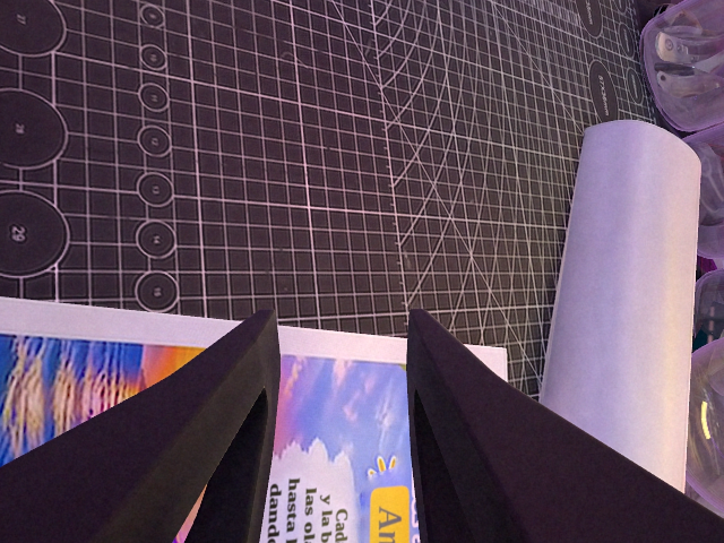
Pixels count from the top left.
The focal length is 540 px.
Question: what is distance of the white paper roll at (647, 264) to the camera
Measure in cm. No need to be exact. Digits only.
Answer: 32

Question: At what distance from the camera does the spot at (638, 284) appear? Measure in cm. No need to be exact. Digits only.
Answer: 31

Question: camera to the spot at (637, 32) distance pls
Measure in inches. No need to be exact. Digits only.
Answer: 18

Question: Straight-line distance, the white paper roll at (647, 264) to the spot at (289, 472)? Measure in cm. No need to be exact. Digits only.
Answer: 24

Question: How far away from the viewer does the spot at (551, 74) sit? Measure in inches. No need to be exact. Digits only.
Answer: 15

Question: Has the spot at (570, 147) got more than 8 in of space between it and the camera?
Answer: Yes.

